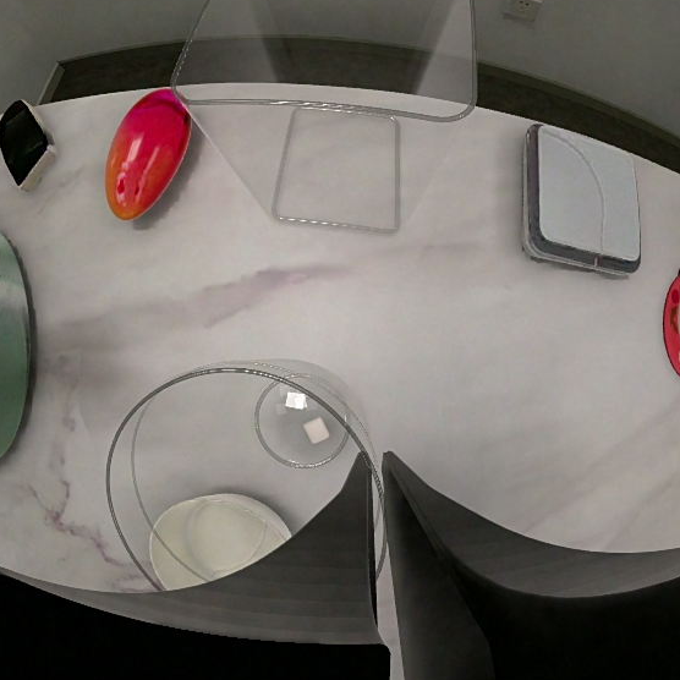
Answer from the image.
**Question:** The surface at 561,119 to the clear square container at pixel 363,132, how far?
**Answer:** Somewhere around 129.3 cm.

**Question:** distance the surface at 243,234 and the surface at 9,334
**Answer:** They're about 23.5 cm apart.

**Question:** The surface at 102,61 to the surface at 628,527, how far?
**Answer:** It comes to 191.5 cm.

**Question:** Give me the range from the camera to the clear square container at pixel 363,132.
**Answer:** 13.2 cm.

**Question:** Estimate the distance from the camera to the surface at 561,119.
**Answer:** Its depth is about 99.1 cm.

